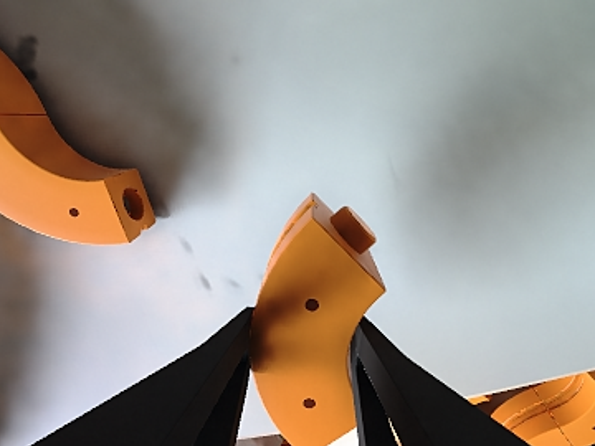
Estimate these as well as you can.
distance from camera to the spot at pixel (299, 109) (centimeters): 16.9
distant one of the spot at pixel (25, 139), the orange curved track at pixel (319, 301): spot at pixel (25, 139)
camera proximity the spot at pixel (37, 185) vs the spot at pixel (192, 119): spot at pixel (37, 185)
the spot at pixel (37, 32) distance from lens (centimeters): 16.1
